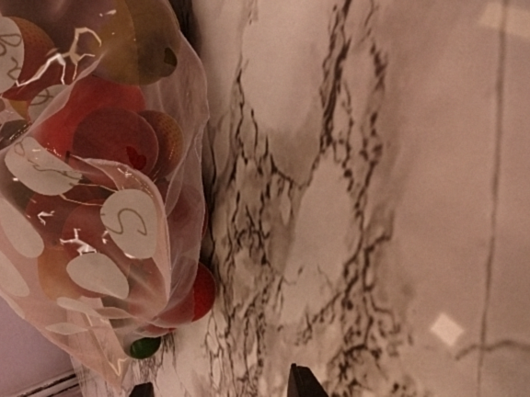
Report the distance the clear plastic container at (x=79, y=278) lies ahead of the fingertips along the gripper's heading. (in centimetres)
8.2 centimetres

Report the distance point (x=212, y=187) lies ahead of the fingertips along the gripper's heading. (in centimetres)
11.5 centimetres

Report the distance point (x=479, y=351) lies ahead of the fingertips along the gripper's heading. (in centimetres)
0.6 centimetres

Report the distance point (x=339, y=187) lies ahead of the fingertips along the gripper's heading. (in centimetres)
5.2 centimetres

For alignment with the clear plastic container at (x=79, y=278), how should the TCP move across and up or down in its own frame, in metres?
left: 0.056 metres, down: 0.031 metres

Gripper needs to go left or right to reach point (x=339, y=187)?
right

